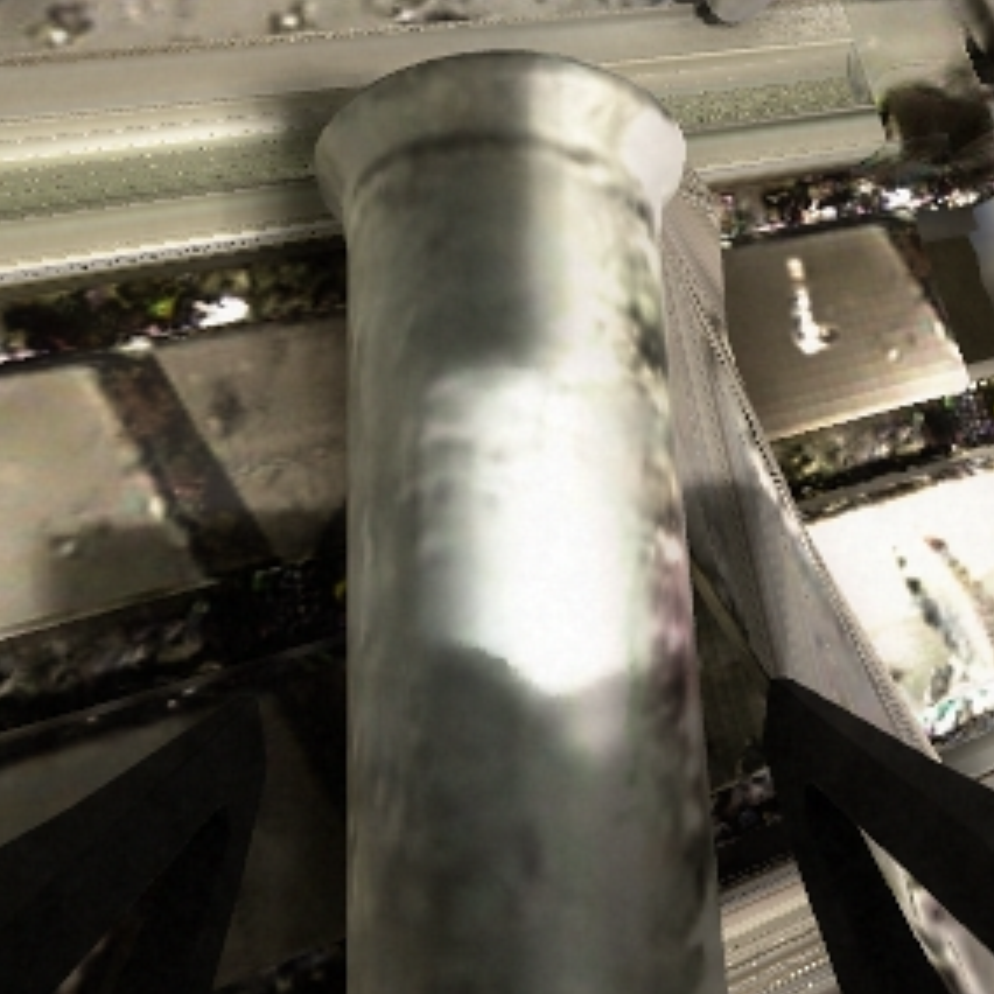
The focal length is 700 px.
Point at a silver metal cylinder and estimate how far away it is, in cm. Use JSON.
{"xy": [540, 747], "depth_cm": 7.8}
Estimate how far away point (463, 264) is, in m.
0.089
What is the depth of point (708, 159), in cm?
15.8
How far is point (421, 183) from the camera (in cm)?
9.3
